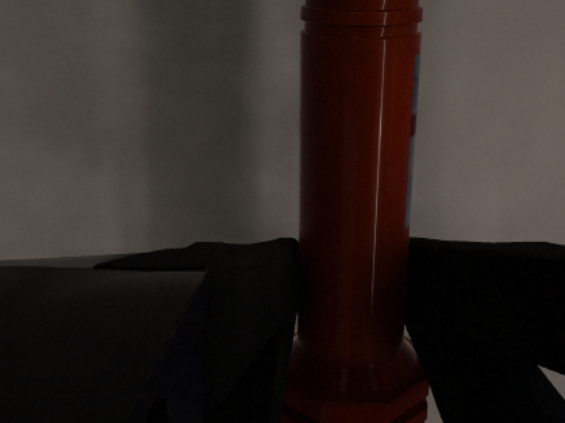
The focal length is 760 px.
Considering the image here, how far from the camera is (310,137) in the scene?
107 mm

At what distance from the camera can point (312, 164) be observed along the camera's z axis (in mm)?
108

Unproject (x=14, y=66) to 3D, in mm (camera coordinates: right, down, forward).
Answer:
(-50, -27, 143)

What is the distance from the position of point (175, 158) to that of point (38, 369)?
10.9 centimetres

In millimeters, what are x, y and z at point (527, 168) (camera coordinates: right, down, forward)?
(48, -9, 149)

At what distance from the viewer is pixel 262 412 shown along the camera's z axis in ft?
0.31

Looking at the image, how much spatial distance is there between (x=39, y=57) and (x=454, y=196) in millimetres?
84

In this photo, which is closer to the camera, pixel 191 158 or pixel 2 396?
pixel 2 396

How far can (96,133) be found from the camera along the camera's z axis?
14.7 cm

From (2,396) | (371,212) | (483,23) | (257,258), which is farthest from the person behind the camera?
(483,23)

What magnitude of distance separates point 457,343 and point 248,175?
0.199 feet

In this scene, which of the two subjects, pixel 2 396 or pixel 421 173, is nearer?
pixel 2 396

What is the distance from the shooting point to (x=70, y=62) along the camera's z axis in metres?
0.14

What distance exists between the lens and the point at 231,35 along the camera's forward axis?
0.14 metres

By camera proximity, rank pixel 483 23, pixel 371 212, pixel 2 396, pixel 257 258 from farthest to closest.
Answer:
pixel 483 23, pixel 371 212, pixel 257 258, pixel 2 396

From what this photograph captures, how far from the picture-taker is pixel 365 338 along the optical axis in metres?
0.11

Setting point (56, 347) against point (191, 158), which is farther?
point (191, 158)

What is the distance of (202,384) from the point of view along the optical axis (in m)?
0.06

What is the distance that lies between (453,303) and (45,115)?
0.288 feet

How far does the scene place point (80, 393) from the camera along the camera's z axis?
40mm

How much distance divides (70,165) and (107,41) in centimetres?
2.6

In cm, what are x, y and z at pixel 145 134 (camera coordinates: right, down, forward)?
(-2.7, -1.5, 14.7)
